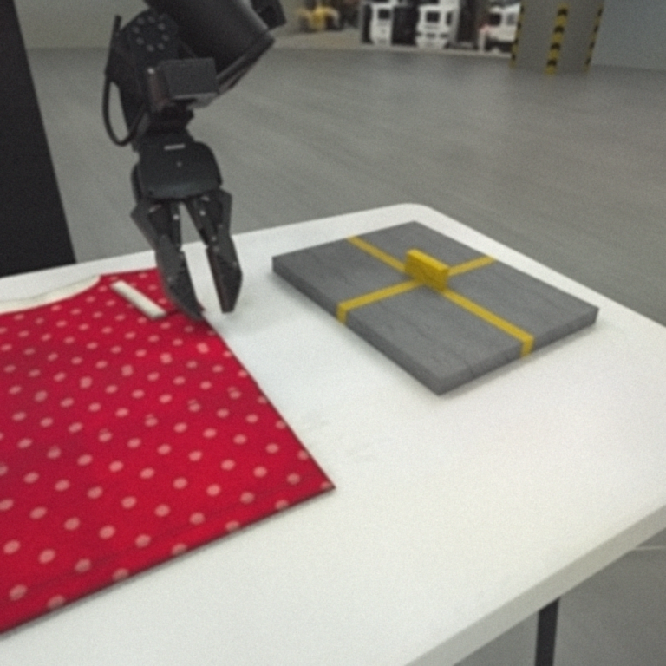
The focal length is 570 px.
Question: In the actual world, the lid at 479,315 is how far from the spot at pixel 232,83 (cm)? No need to be exact.
Answer: 35 centimeters.

Question: What's the range from the camera to the lid at 479,315 (cm)? No need to be exact.
Answer: 59 centimeters.

Question: which of the spot at pixel 59,459 and the spot at pixel 76,283 does the camera see from farther away
Answer: The spot at pixel 76,283.

Question: checking depth order, the spot at pixel 65,261 or the spot at pixel 597,525 nearer the camera?
Answer: The spot at pixel 597,525.

Question: Need the farther of the spot at pixel 94,625 and the spot at pixel 232,83 from the camera.
Answer: The spot at pixel 232,83.

